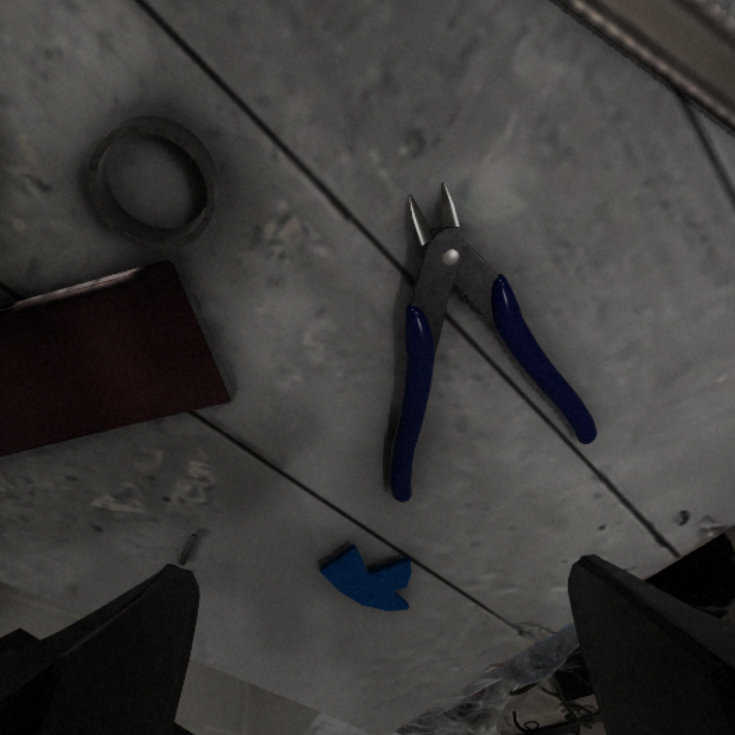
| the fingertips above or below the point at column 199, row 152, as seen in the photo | below |
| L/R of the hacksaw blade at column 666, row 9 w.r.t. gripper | right |
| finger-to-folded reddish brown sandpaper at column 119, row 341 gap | 4.8 in |
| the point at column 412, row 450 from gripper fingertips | 4.4 in |
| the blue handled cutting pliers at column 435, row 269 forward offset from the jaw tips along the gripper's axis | 4.0 in |
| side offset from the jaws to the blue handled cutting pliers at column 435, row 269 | right by 0.8 in |
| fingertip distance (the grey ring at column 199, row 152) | 4.7 in |
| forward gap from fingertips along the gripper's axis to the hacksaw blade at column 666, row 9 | 4.9 in |
